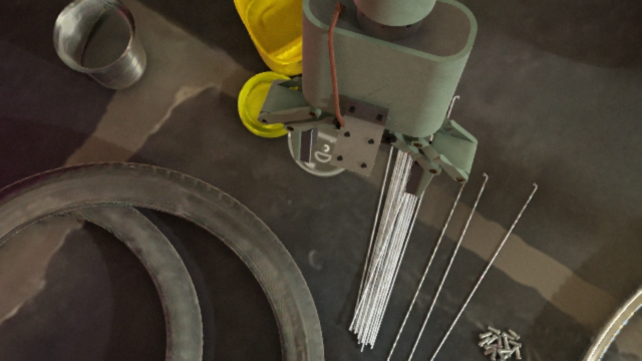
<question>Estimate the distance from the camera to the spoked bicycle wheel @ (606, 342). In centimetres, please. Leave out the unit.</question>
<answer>87.6</answer>
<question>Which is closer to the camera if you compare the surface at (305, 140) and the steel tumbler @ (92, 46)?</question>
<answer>surface at (305, 140)</answer>
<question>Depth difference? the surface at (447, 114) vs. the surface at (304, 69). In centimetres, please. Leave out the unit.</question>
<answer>42.9</answer>
